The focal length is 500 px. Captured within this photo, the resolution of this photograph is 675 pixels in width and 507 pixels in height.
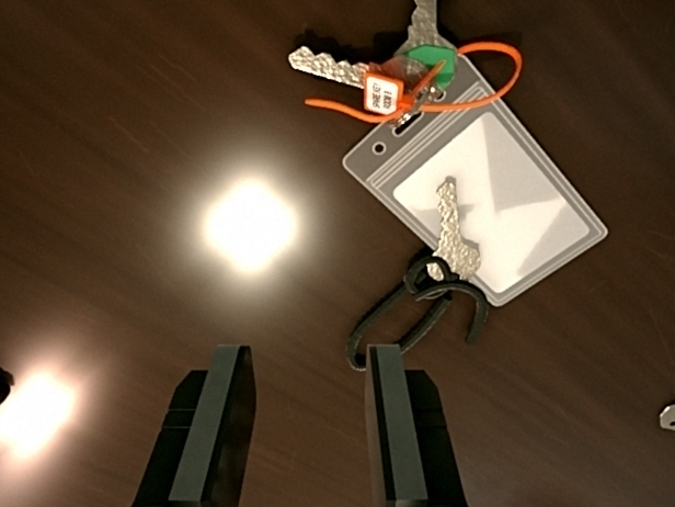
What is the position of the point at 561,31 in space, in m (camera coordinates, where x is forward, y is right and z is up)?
(0.184, 0.082, 0.081)

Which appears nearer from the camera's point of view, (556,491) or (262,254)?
(262,254)

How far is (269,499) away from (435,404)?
29.5 centimetres

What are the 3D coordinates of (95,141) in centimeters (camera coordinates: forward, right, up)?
(20.6, -9.9, 4.6)

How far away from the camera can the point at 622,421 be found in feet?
1.00

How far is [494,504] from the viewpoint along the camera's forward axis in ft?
1.16

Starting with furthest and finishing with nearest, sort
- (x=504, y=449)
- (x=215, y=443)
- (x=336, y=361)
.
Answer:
(x=504, y=449), (x=336, y=361), (x=215, y=443)

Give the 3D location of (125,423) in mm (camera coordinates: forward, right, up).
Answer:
(304, -129, -103)

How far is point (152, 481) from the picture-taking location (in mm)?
86

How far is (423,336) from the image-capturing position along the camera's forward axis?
26.6 centimetres

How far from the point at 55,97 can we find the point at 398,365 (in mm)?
176

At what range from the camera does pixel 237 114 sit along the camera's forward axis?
200 millimetres

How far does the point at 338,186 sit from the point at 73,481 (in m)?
0.28

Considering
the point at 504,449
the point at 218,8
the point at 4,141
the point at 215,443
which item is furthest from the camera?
the point at 504,449

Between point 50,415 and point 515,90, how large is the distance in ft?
1.01

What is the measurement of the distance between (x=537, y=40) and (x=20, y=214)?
0.747 feet

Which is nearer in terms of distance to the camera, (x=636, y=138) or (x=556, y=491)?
(x=636, y=138)

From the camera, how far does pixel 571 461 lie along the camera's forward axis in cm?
32.6

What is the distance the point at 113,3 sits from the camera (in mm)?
178

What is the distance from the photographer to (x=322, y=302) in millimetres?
253

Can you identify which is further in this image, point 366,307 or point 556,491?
point 556,491

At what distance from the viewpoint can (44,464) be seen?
327 mm

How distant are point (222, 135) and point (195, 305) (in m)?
0.09
